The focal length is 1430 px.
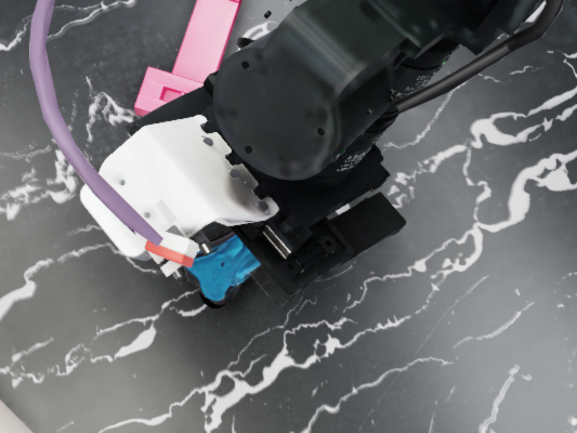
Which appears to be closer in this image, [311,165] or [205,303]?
[311,165]

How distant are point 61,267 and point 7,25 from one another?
6.04 inches

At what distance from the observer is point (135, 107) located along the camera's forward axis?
2.745 ft

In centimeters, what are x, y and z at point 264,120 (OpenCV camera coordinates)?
(-1.0, -3.9, 57.7)

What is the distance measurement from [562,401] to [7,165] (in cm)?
34.8

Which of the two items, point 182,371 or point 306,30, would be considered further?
point 182,371

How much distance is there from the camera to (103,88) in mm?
853

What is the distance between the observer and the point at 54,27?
861 mm

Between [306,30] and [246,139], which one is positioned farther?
[246,139]

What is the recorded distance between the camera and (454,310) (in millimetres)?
826

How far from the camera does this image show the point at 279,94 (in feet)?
1.86

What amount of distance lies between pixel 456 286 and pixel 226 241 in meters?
0.14

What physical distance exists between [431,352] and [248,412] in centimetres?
11.0

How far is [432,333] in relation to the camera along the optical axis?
822 mm

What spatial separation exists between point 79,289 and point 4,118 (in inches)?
4.45

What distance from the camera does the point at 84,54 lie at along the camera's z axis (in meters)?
0.86

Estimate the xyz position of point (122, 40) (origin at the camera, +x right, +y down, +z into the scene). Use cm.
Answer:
(-9.9, -10.6, 86.1)

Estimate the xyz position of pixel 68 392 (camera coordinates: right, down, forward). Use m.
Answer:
(-0.123, 0.099, 0.806)

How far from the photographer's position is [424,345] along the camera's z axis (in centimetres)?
82.0

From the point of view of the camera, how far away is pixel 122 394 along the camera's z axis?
80.7cm

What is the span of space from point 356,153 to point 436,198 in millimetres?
185

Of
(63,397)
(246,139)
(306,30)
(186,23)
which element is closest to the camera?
(306,30)

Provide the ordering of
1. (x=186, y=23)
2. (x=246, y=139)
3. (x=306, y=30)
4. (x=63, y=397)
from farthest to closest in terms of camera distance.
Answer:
(x=186, y=23) → (x=63, y=397) → (x=246, y=139) → (x=306, y=30)
